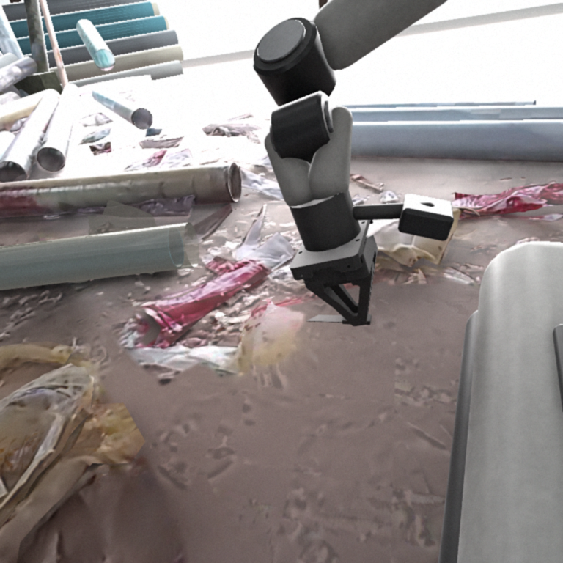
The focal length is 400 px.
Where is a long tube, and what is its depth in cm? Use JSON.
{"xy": [123, 250], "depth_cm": 70.4}
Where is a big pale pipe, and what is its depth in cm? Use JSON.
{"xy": [475, 144], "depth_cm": 92.4}
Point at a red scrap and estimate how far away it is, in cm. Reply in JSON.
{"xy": [169, 317], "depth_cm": 61.3}
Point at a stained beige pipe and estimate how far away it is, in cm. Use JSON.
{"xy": [94, 188], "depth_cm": 100.7}
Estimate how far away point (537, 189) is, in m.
0.731
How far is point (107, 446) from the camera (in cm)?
40.7
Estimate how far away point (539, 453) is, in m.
0.184
